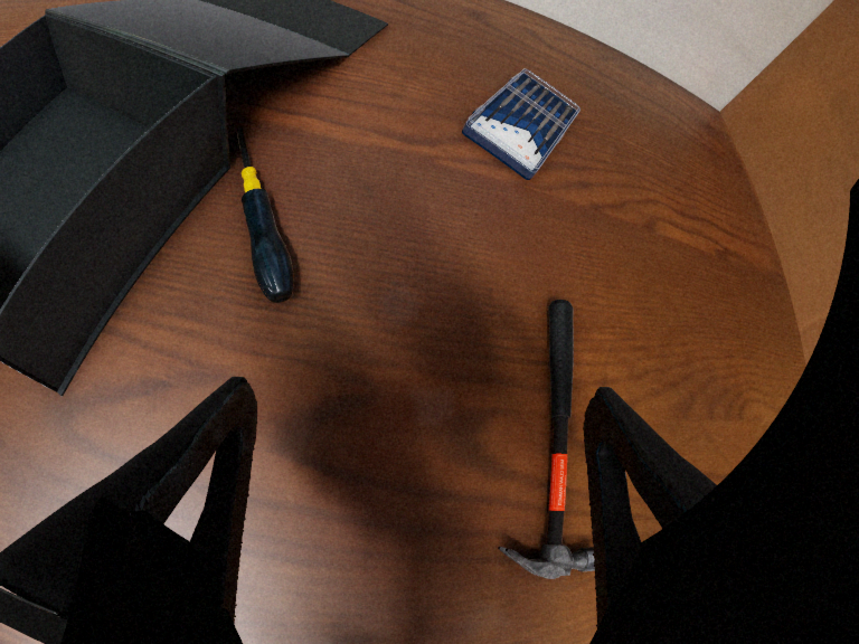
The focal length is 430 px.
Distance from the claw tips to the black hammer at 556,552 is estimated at 17.8 cm.
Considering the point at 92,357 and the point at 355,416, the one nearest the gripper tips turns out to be the point at 355,416.
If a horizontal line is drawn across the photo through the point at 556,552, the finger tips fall above it.
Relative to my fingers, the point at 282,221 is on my left.
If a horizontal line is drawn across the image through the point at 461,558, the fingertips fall above it.
